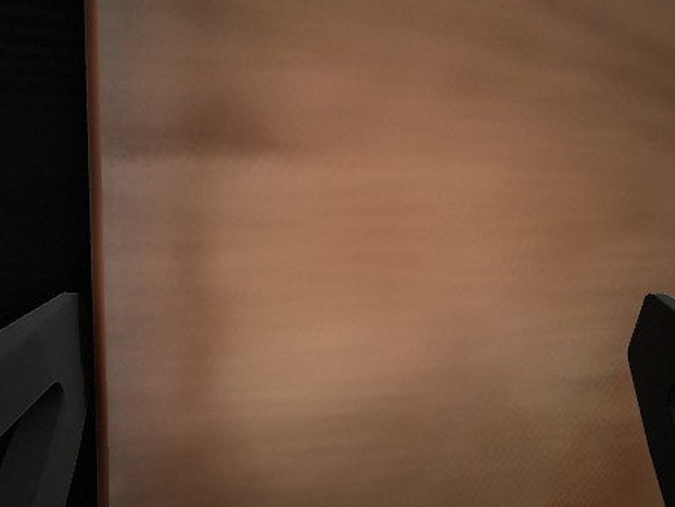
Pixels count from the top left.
d(the surface at x=25, y=226, the surface at x=372, y=248): 2.5 in.
the surface at x=246, y=222 camera distance: 4.5 in.
the surface at x=251, y=258 depth (from camera): 4.6 in.
lens-to-surface at x=25, y=226 distance: 5.1 in.
depth at the surface at x=72, y=122: 5.0 in.
the surface at x=651, y=158 distance from viewpoint: 5.2 in.
the surface at x=372, y=248 camera range: 4.8 in.
